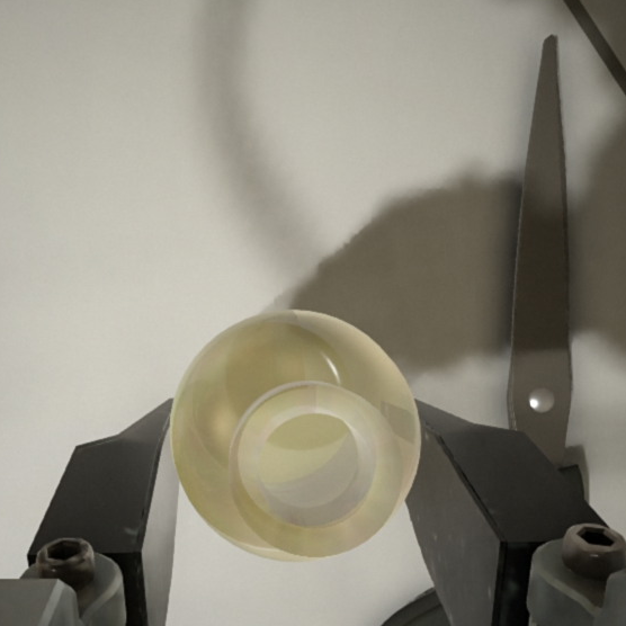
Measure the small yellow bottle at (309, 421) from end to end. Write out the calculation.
True size ≈ 3.3 cm
Edge pixels: (207, 524), (382, 349)
Size in pixels = √((382 - 207)² + (524 - 349)²) = 247 px
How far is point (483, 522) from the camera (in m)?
0.079
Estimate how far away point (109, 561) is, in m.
0.071
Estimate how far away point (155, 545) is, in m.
0.087
